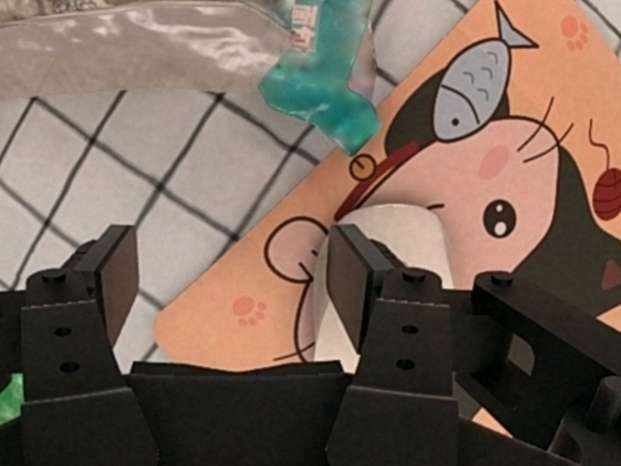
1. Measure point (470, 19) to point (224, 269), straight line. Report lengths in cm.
15.4 centimeters.
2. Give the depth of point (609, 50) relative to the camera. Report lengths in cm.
18.5 centimeters.
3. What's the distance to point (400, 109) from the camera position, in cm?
18.4 centimeters.
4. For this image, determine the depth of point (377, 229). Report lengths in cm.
17.7 centimeters.
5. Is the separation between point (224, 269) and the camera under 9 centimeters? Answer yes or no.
No.
